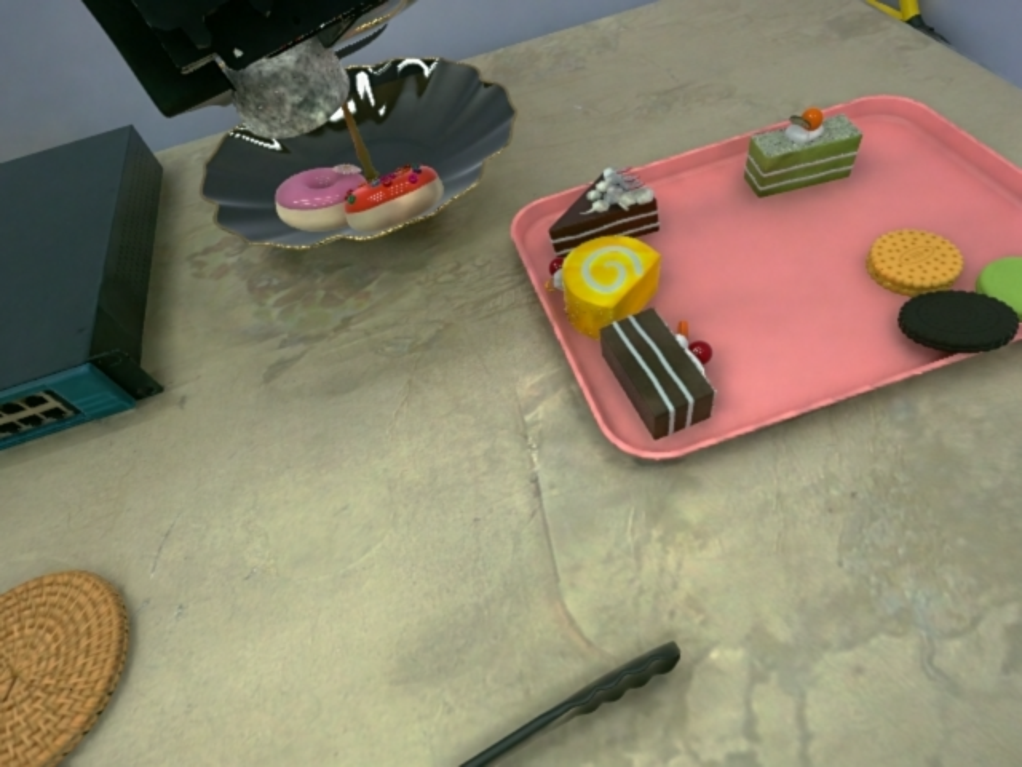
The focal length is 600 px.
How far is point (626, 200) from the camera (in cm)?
37.5
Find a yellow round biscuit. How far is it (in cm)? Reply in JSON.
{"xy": [895, 253], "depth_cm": 34.4}
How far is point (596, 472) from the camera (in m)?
0.307
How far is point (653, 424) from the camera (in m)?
0.297
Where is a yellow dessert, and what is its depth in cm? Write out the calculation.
Pixel: (598, 291)
Edges: (563, 308), (649, 247)
Size in pixels = sqrt((649 - 563)^2 + (308 - 247)^2) = 105 px
Physical size: about 6.1 cm
Distance from the camera = focal length * physical size / size in pixels = 600 * 6.1 / 105 = 34.9 cm
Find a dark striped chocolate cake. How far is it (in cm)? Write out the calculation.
Pixel: (661, 403)
Edges: (635, 315), (699, 422)
Size in pixels = sqrt((699 - 635)^2 + (422 - 315)^2) = 125 px
Physical size: about 6.7 cm
Distance from the camera = focal length * physical size / size in pixels = 600 * 6.7 / 125 = 32.2 cm
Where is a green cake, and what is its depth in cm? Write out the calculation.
Pixel: (794, 154)
Edges: (793, 115), (810, 185)
Size in pixels = sqrt((810 - 793)^2 + (185 - 115)^2) = 72 px
Physical size: about 4.8 cm
Distance from the camera = focal length * physical size / size in pixels = 600 * 4.8 / 72 = 40.0 cm
